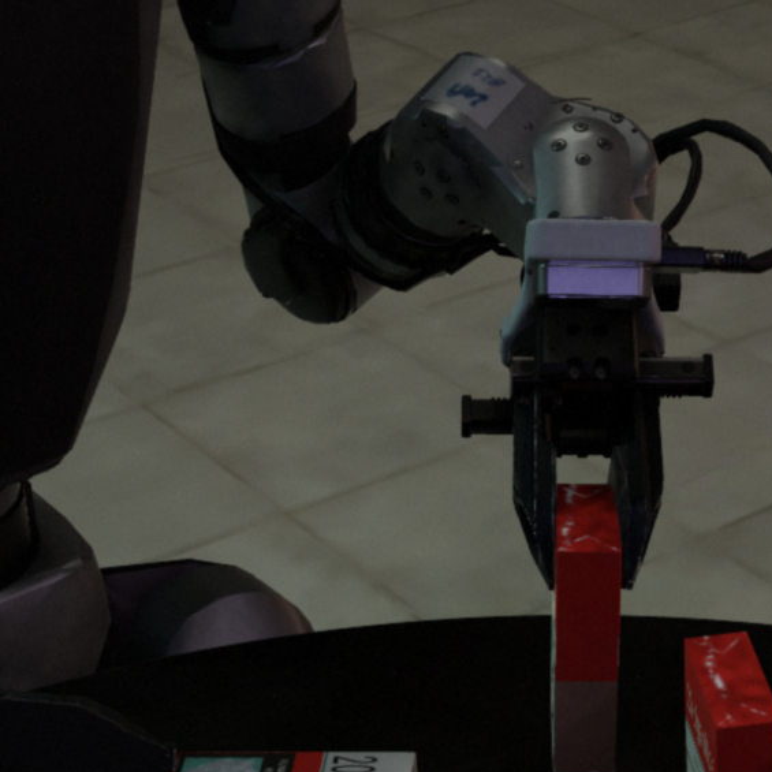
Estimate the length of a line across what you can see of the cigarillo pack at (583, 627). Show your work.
Actual size: about 2.4 cm
Opposite edges: (552, 627), (618, 629)
Apparent size = sqrt((618 - 552)^2 + (629 - 627)^2) = 66 px
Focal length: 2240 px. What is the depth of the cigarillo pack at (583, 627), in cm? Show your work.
Depth = focal length * actual size / apparent size = 2240 * 2.4 / 66 = 81.5 cm
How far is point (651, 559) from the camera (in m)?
2.390
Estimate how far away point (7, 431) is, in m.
0.942
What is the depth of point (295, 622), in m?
1.087
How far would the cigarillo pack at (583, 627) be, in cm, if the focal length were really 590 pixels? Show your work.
Depth = focal length * actual size / apparent size = 590 * 2.4 / 66 = 21.5 cm
